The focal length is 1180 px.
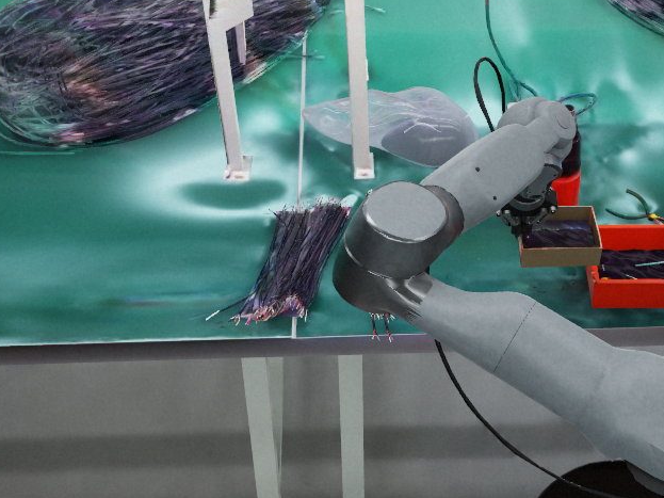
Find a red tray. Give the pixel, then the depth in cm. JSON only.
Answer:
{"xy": [635, 243], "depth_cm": 186.6}

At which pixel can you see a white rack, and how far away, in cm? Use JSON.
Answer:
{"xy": [221, 59], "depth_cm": 189.9}

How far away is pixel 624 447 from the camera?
44.08 inches

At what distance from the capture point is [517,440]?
2.542m

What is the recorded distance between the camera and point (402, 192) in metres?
1.218

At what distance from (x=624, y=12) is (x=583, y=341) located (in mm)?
1398

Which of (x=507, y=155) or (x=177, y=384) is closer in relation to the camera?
(x=507, y=155)

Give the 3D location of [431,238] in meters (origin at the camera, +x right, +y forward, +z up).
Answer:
(0.100, 1.185, 0.011)

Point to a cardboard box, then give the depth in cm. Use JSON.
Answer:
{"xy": [583, 211], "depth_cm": 177.9}

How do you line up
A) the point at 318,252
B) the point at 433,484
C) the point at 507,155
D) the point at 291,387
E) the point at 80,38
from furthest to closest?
1. the point at 291,387
2. the point at 433,484
3. the point at 80,38
4. the point at 318,252
5. the point at 507,155

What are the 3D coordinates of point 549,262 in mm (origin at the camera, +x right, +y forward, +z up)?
(321, 1736, -21)

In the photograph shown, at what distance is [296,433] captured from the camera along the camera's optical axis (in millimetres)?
2575

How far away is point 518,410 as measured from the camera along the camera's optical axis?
260.2 centimetres

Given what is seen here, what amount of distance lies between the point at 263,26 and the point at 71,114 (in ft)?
1.423

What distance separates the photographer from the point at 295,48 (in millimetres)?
2316

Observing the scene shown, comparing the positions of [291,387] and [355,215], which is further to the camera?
[291,387]

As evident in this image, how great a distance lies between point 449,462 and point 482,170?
1313mm

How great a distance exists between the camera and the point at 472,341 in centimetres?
117.3

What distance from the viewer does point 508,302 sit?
1175 mm

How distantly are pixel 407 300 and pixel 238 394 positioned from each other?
1.520 metres
